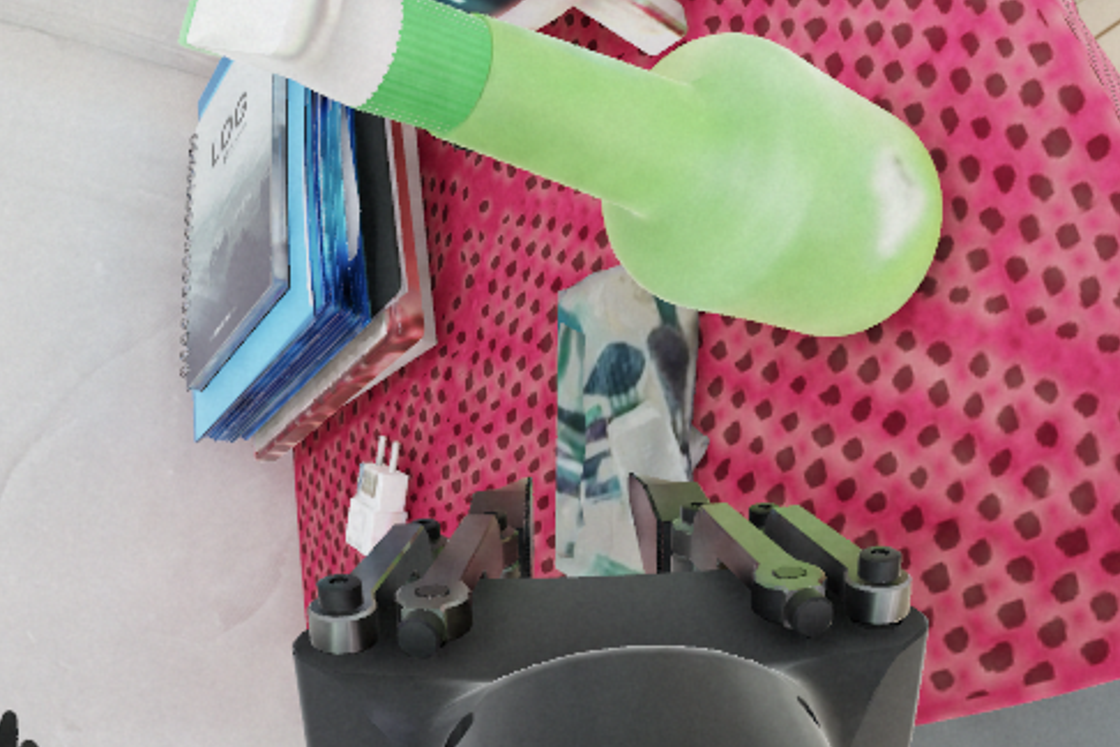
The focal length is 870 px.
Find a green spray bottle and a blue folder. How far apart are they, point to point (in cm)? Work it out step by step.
Green spray bottle: at (708, 130), depth ≈ 22.1 cm
Blue folder: at (208, 404), depth ≈ 58.1 cm
Offset across the image ≈ 29.6 cm
Depth offset = 58.1 - 22.1 = 36.0 cm
Distance = √(offset across the image² + depth offset²) = √(29.6² + 36.0²) = 46.6 cm
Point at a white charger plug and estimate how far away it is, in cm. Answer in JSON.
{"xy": [374, 487], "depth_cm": 49.1}
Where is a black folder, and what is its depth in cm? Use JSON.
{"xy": [376, 213], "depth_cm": 49.7}
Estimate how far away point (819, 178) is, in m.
0.22
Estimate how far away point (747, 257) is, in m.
0.22
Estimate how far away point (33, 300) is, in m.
0.62
